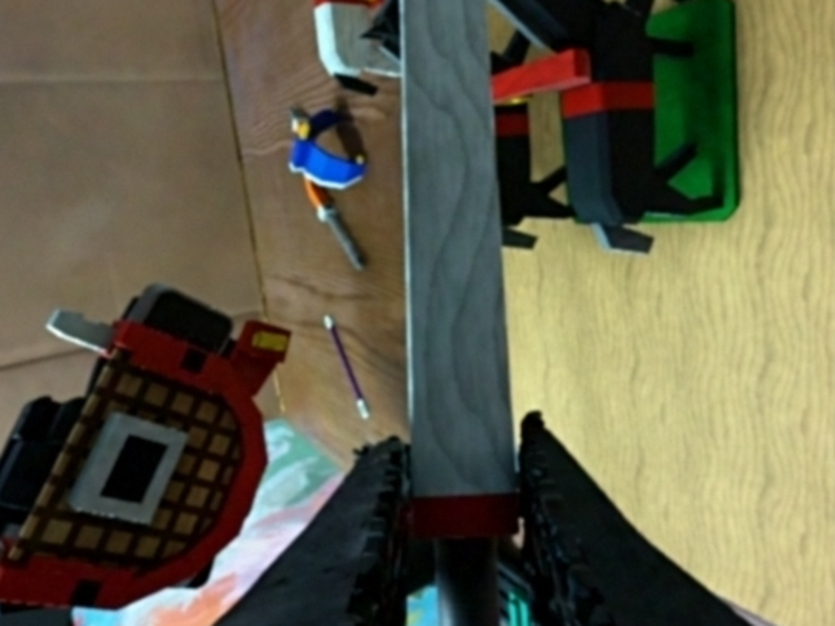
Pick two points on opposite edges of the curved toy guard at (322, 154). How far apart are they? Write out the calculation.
True span ≈ 7.3 cm
Edge pixels: (306, 122), (339, 187)
Span in pixels = √((339 − 306)² + (187 − 122)²) = 73 px
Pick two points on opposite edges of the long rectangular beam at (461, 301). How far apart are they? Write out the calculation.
True span ≈ 1.6 cm
Edge pixels: (407, 303), (506, 300)
Span in pixels = √((506 − 407)² + (303 − 300)²) = 99 px
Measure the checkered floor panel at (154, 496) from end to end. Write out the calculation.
True span ≈ 5.4 cm
Edge pixels: (62, 450), (209, 524)
Span in pixels = √((209 − 62)² + (524 − 450)²) = 165 px
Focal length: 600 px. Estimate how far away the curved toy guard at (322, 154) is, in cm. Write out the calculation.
Depth = focal length × true span ÷ span in pixels = 600 × 7.3 ÷ 73 = 60.0 cm
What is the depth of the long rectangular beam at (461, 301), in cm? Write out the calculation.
Depth = focal length × true span ÷ span in pixels = 600 × 1.6 ÷ 99 = 9.7 cm
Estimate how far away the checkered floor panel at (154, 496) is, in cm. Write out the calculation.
Depth = focal length × true span ÷ span in pixels = 600 × 5.4 ÷ 165 = 19.6 cm
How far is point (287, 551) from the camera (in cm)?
6.4
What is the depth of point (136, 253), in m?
0.931
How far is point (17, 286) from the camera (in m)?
0.859
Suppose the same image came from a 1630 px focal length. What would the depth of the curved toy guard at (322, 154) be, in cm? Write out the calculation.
Depth = focal length × true span ÷ span in pixels = 1630 × 7.3 ÷ 73 = 163.0 cm
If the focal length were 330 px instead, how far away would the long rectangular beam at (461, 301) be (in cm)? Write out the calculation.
Depth = focal length × true span ÷ span in pixels = 330 × 1.6 ÷ 99 = 5.3 cm
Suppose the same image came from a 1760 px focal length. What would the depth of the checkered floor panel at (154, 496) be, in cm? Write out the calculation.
Depth = focal length × true span ÷ span in pixels = 1760 × 5.4 ÷ 165 = 57.6 cm
